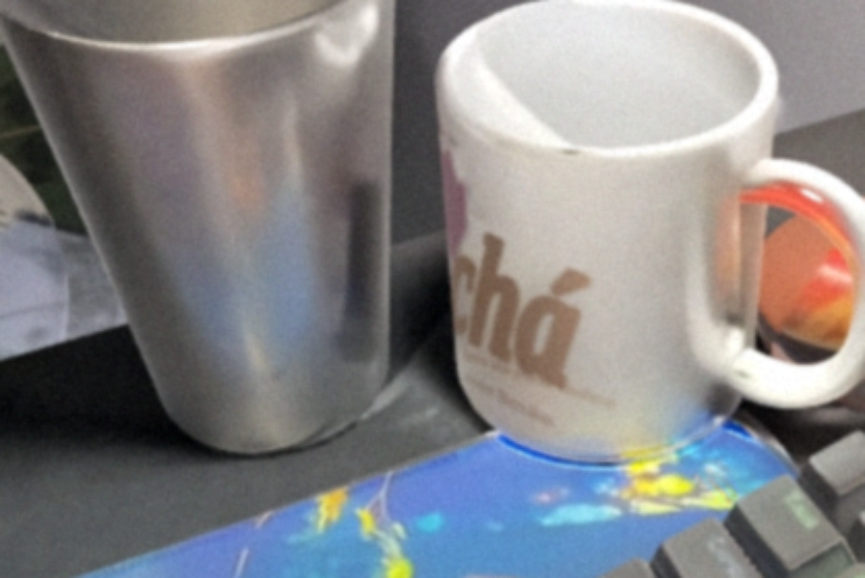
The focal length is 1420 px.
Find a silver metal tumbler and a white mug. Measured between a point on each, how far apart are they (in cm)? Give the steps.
Silver metal tumbler: pixel (207, 92), depth ≈ 29.6 cm
White mug: pixel (599, 191), depth ≈ 32.2 cm
Offset in the image plane ≈ 8.4 cm
Depth offset = 32.2 - 29.6 = 2.6 cm
Total distance = √(offset in the image plane² + depth offset²) = √(8.4² + 2.6²) = 8.8 cm
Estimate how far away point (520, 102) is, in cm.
38.9
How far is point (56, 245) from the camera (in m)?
1.215
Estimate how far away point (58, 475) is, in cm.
37.8
